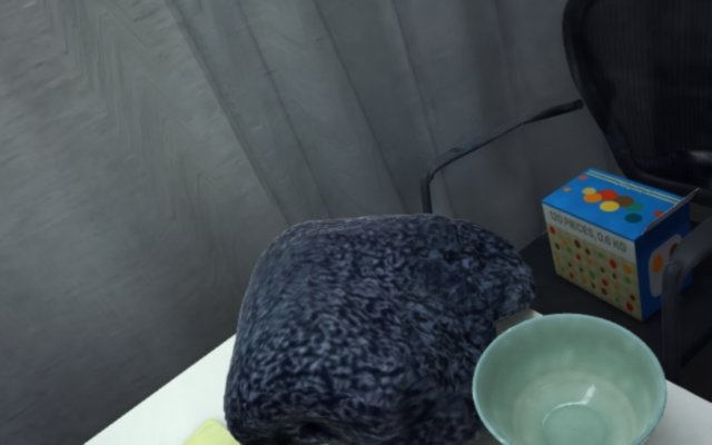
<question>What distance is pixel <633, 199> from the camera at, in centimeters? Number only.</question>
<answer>106.8</answer>
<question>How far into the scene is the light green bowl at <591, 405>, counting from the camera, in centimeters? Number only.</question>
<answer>55.8</answer>
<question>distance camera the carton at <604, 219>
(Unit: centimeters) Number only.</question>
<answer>105.0</answer>
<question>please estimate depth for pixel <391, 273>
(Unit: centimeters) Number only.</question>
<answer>65.0</answer>
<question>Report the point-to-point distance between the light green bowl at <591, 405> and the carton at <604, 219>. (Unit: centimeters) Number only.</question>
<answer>57.9</answer>
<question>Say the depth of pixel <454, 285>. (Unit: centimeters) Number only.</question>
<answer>62.2</answer>
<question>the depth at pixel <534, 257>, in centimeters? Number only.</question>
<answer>134.7</answer>
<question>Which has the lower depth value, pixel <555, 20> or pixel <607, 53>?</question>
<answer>pixel <607, 53></answer>
